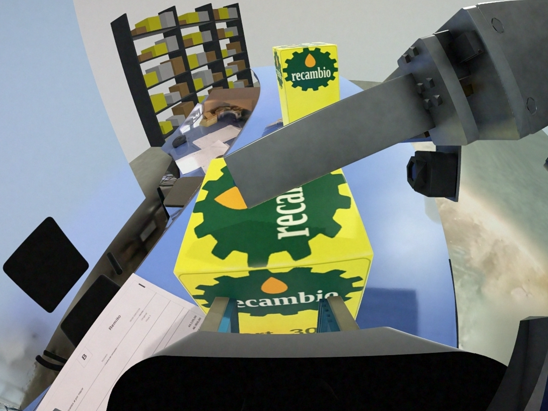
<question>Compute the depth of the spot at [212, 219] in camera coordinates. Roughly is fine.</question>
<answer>About 11 cm from the camera.</answer>
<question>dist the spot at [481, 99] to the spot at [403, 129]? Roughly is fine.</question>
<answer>Around 3 cm, point to point.</answer>
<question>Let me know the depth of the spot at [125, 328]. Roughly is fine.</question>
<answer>Close to 17 cm.</answer>
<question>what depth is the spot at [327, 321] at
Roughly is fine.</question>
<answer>The camera is 9 cm from the spot at [327, 321].</answer>
